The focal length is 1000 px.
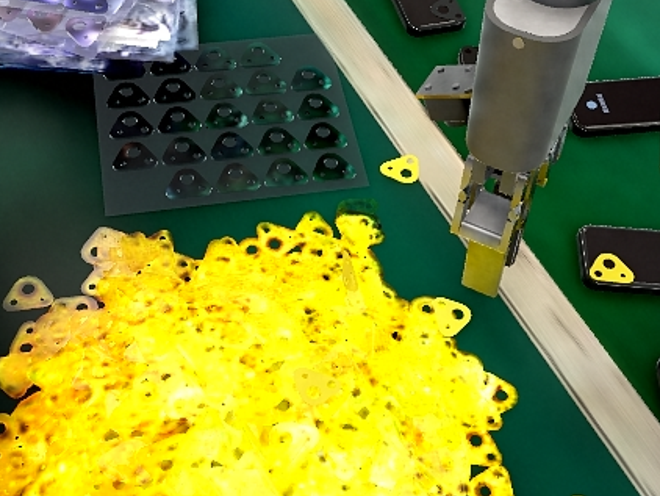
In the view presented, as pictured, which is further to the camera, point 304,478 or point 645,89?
point 645,89

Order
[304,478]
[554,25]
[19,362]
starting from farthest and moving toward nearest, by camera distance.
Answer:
[19,362]
[304,478]
[554,25]

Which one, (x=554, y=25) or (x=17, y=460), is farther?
(x=17, y=460)

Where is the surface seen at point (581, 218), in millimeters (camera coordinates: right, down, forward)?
(167, -20, 664)

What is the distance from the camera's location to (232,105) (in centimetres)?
69.3

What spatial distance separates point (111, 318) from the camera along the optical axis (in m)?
0.586

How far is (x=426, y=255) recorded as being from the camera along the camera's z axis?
635mm

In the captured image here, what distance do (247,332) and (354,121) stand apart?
0.194 metres

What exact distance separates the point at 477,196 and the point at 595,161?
19.0 cm

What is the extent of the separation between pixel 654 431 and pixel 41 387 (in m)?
0.349

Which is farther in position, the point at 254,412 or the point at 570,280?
the point at 570,280

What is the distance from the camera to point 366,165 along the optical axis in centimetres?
67.5

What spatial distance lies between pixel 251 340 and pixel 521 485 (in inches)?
6.74

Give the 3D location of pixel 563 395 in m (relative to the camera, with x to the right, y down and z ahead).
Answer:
(0.137, 0.086, 0.584)

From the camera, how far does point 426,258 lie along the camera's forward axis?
0.633 meters

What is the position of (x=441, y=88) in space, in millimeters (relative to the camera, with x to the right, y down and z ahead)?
(57, -81, 509)

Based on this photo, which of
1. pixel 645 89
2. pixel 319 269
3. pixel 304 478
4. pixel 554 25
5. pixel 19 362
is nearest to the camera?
pixel 554 25

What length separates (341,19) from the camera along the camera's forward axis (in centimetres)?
75.4

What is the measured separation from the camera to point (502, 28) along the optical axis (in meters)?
0.420

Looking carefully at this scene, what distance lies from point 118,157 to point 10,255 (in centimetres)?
9.8

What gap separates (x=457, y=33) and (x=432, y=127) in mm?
103

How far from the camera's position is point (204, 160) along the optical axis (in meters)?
0.665

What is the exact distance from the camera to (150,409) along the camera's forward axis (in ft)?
1.773
